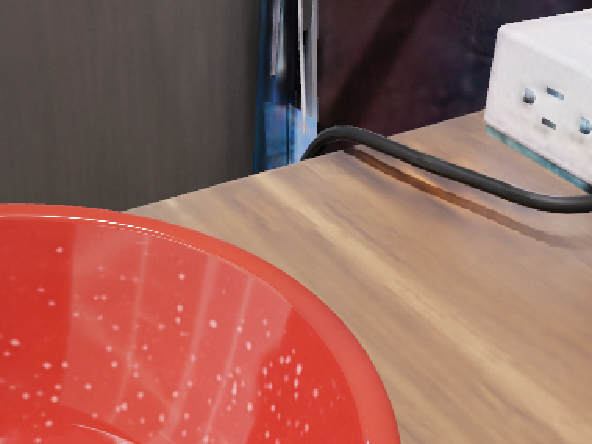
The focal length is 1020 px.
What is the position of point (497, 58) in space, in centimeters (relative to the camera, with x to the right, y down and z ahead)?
(8.2, -6.6, 40.6)

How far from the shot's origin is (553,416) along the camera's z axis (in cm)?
27.9

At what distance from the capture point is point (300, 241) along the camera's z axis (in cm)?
35.0

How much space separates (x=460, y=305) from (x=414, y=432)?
60 mm

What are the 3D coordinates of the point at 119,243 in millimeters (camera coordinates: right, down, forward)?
(-42, 5, 252)

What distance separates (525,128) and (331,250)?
10.9 centimetres

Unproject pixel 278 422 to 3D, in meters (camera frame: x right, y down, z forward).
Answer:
(-0.003, 0.044, 0.227)

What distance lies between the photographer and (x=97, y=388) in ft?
0.84

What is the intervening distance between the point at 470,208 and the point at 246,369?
15.9cm

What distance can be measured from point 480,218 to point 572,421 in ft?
0.35

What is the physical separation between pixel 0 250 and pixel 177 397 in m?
0.06

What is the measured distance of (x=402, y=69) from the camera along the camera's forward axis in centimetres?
55.8

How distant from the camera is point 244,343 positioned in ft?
0.78

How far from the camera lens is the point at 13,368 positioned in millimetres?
259

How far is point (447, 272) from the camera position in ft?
1.10

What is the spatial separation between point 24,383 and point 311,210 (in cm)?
13.6

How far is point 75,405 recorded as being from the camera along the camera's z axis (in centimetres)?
25.8

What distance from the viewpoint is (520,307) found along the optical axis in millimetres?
322
